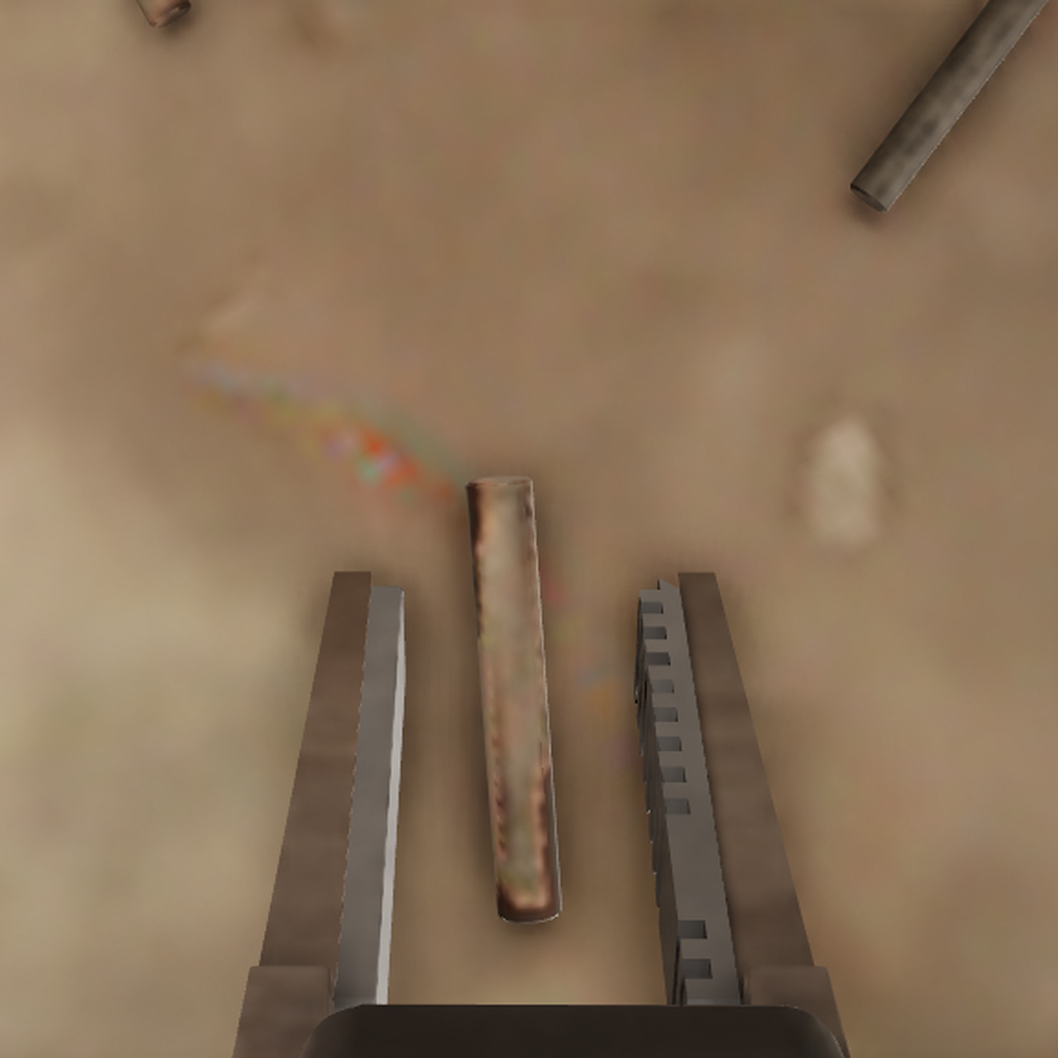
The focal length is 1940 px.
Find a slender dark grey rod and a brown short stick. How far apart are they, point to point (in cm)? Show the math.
Slender dark grey rod: pixel (882, 188), depth ≈ 18.1 cm
Brown short stick: pixel (509, 682), depth ≈ 18.5 cm
Difference across the image ≈ 5.8 cm
Depth difference = 18.5 - 18.1 = 0.4 cm
Straight-line distance = sqrt(difference across the image^2 + depth difference^2) = sqrt(5.8^2 + 0.4^2) = 5.8 cm
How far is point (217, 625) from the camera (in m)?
0.192
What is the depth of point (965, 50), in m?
0.180
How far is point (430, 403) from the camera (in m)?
0.189
